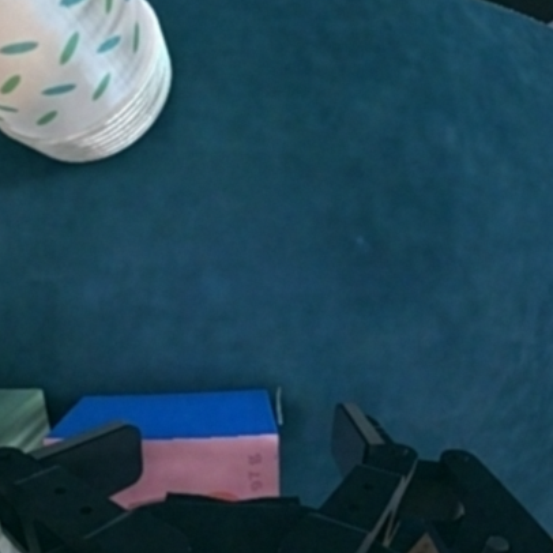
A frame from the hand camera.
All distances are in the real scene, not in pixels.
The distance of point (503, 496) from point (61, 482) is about 10 cm.
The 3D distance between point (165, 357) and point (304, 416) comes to 7 cm.
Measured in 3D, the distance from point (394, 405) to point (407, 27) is 18 cm.
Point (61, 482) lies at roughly 7 cm from the camera.
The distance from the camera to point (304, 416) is 17 cm.
